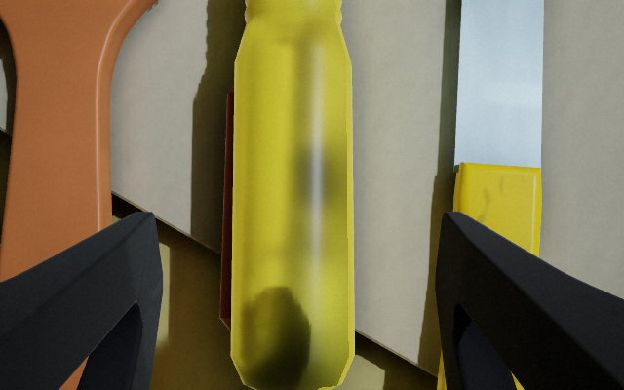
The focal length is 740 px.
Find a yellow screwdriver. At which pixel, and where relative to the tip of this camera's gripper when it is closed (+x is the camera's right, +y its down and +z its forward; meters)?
(272,257), offset (-0.006, 0.005, 0.039)

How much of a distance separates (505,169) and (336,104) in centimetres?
4.3

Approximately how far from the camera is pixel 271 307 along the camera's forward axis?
0.151m

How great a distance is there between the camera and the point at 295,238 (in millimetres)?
153

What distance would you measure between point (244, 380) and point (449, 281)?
2.65 inches

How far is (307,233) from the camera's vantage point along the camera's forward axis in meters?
0.153

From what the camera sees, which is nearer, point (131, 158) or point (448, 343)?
point (448, 343)

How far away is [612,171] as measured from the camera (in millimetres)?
181

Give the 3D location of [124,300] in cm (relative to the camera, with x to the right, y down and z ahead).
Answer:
(-2.4, 1.3, 9.3)

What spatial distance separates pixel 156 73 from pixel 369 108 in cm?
5.4

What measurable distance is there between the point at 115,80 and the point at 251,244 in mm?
62

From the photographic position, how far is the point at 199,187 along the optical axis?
18.2 cm

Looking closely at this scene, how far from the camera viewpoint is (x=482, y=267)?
0.086 meters

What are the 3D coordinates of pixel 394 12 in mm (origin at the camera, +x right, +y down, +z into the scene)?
(21, -47, 188)

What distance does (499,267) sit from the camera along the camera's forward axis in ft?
0.264

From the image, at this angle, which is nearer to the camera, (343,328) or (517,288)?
(517,288)

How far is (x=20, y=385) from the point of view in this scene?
0.210 ft

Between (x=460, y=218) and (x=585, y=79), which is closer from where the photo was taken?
(x=460, y=218)
